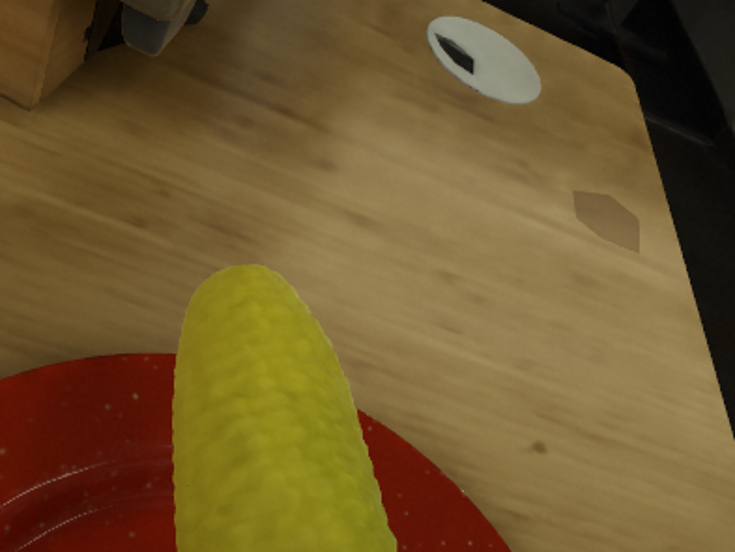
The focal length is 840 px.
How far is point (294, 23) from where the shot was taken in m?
0.517

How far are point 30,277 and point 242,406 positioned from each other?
187 mm

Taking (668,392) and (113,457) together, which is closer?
(113,457)

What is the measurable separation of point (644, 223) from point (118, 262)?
0.350 m

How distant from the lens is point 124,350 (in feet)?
1.037

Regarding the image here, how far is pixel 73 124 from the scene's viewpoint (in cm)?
37.9

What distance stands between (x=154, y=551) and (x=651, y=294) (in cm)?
33.7

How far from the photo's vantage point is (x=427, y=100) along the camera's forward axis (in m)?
0.528

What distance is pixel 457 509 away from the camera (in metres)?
0.309

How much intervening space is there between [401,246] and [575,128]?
0.739ft

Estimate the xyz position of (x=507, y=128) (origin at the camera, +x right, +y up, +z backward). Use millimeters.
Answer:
(91, 96, -550)

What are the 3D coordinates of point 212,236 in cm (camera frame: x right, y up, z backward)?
(-7.0, 1.8, -37.3)

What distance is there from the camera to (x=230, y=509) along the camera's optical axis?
0.151 m

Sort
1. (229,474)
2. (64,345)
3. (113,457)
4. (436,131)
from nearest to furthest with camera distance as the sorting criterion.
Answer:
(229,474), (113,457), (64,345), (436,131)

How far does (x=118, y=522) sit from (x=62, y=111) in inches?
7.89

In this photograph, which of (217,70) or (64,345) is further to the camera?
(217,70)

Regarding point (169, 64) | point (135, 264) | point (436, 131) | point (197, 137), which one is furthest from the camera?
point (436, 131)

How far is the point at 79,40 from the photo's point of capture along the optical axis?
385 mm

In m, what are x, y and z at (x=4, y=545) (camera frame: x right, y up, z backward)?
(-0.109, -0.081, -0.248)

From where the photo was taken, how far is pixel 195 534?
0.153 m

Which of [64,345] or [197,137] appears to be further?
[197,137]

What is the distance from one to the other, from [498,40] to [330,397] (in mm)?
501

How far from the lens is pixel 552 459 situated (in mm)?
380
